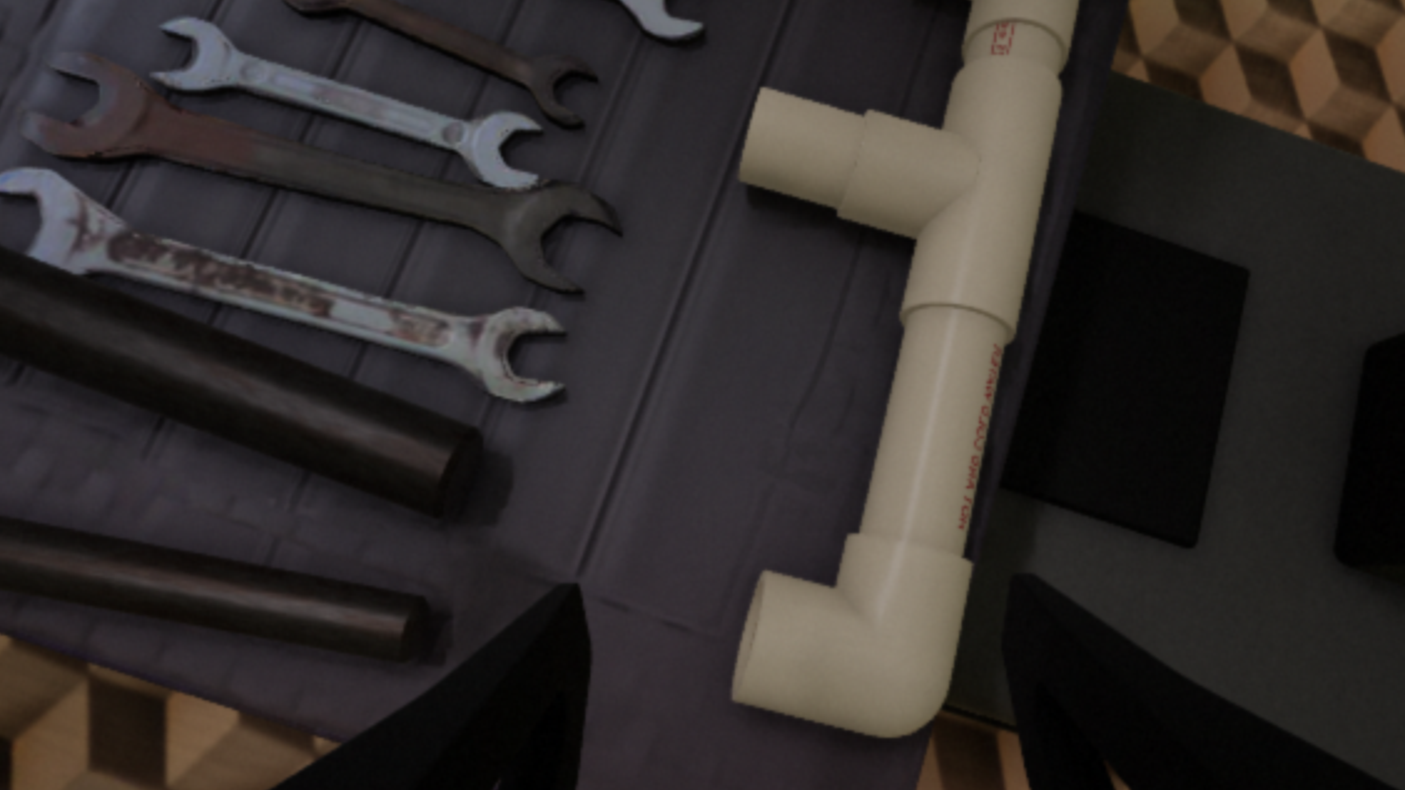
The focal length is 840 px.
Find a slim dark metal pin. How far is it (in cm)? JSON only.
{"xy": [43, 569], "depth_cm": 23.5}
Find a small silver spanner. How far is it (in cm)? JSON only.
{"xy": [277, 88], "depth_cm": 28.5}
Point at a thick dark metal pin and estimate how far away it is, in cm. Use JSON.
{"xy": [315, 404], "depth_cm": 24.2}
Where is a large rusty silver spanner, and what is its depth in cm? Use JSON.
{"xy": [482, 350], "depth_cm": 27.6}
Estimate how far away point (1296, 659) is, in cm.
53.3
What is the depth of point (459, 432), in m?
0.250
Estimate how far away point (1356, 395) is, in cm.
57.1
